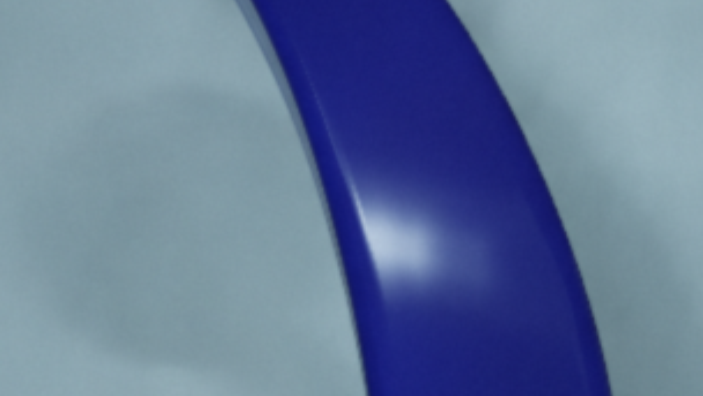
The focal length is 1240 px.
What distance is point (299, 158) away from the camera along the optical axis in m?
0.253

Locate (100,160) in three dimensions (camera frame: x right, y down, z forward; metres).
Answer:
(-0.050, -0.007, 0.252)

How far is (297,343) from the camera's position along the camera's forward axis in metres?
0.233

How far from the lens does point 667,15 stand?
0.275 metres

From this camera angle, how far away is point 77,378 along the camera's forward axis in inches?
8.99

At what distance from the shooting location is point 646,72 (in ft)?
0.875

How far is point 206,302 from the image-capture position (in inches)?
9.32

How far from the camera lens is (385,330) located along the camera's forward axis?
0.438ft

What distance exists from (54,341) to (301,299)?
0.152 feet

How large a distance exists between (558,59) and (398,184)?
135 mm

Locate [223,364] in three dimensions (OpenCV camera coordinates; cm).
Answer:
(-2.4, 3.1, 23.0)

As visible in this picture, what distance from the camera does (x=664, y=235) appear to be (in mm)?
246
